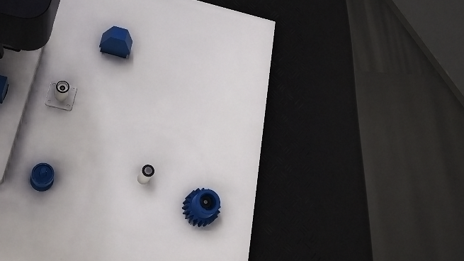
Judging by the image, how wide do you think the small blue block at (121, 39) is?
I'd put it at 20 millimetres.
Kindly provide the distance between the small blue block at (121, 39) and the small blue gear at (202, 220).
Roughly 126 millimetres.
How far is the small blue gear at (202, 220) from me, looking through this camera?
Looks like 405 millimetres.
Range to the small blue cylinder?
It's roughly 391 millimetres from the lens.
